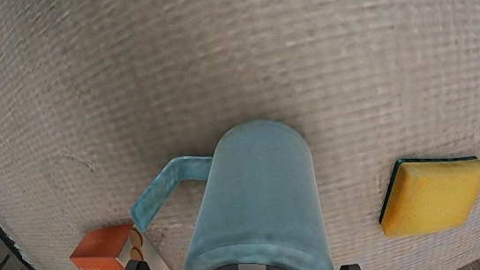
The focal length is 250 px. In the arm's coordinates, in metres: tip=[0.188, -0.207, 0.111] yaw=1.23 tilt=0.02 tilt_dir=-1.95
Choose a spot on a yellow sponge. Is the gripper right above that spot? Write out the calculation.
Yellow sponge: pixel (455, 187)
Spot straight below the gripper: (253, 159)
Error right in the picture ≈ 0.173 m
Error up in the picture ≈ -0.011 m
Picture right, in the arm's axes = (cos(yaw), sin(yaw)) = (cos(1.23), sin(1.23)) = (0.334, 0.942)
Picture up, in the arm's axes = (-sin(yaw), cos(yaw)) = (-0.942, 0.334)
Move = error right × picture right + error up × picture up = 0.173 × (0.334, 0.942) + (-0.011) × (-0.942, 0.334) = (0.068, 0.159) m
Goal = tip + move = (0.188, -0.207) + (0.068, 0.159) = (0.256, -0.048) m
Length of the move = √(0.068² + 0.159²) = 0.173 m
Lined up (within 0.02 m)? 0.173 ≥ 0.02, so no
